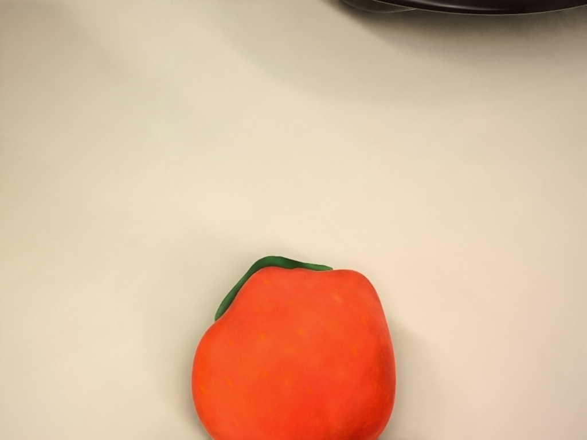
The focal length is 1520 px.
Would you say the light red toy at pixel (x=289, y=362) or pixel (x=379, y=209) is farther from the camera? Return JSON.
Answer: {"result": "pixel (x=379, y=209)"}
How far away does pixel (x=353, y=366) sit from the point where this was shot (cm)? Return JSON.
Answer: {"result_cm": 38.4}
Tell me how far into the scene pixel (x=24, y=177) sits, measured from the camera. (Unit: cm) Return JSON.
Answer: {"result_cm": 44.9}
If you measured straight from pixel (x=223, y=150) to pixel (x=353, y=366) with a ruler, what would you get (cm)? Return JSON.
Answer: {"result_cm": 10.7}
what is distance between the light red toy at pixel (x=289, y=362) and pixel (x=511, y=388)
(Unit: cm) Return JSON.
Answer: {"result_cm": 8.8}
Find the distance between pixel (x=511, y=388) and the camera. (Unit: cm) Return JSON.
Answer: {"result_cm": 44.0}
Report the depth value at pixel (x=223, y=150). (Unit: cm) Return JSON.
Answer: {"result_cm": 46.6}
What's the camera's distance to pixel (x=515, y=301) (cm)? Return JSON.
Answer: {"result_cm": 45.6}
